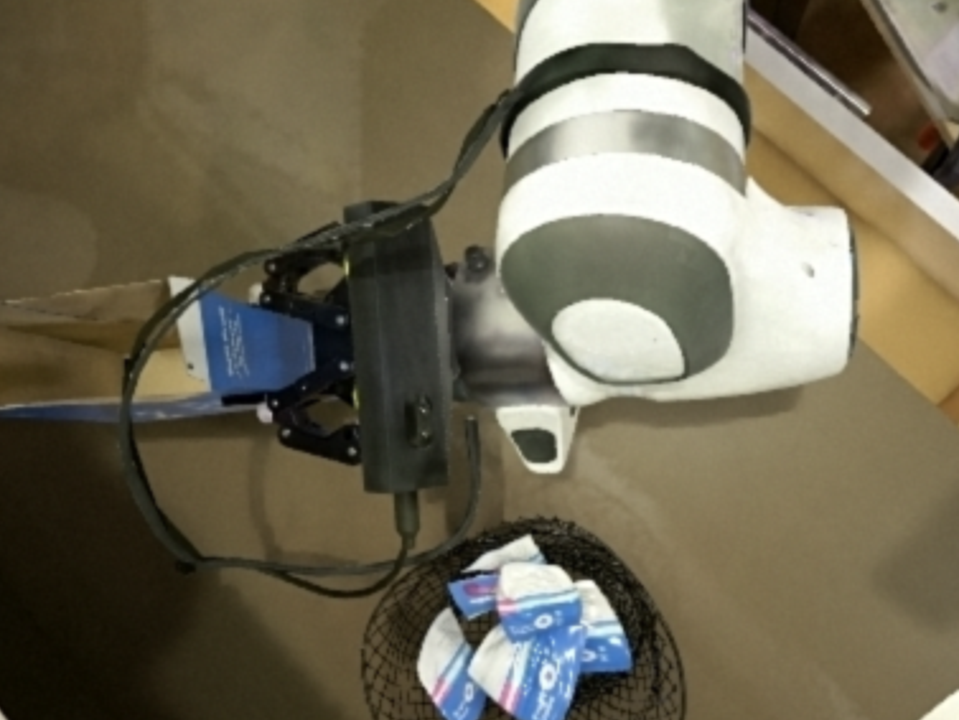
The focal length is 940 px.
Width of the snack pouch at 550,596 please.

5.3 cm.

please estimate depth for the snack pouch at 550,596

62.6 cm.

